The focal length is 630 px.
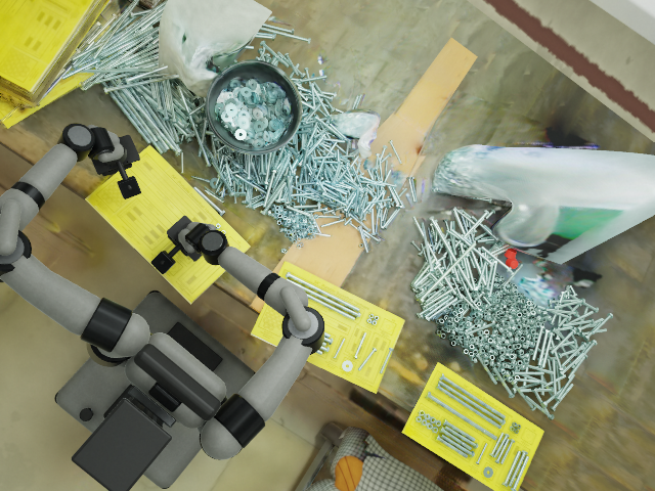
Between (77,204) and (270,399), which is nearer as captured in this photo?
(270,399)

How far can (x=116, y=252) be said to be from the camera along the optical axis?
91.16 inches

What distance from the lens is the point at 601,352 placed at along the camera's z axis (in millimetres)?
1930

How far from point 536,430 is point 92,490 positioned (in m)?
1.474

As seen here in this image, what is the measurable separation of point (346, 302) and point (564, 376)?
27.25 inches

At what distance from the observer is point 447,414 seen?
1.763m

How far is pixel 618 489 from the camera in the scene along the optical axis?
6.096 feet

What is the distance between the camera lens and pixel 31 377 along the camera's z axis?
2168 mm

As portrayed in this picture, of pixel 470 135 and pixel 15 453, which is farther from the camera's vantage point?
pixel 15 453

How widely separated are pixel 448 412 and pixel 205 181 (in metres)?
0.930

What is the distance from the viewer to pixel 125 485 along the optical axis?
105.4 cm

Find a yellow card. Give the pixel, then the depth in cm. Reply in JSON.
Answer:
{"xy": [370, 371], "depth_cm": 173.0}

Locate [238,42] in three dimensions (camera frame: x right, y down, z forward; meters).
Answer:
(-0.237, -0.543, 1.687)

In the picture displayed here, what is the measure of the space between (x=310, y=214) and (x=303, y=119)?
0.909ft

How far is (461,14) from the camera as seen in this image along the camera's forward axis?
6.670ft

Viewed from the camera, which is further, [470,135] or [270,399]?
[470,135]

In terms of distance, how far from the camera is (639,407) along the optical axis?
1927mm

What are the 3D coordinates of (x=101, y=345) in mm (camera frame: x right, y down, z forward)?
(-413, 183, 1156)
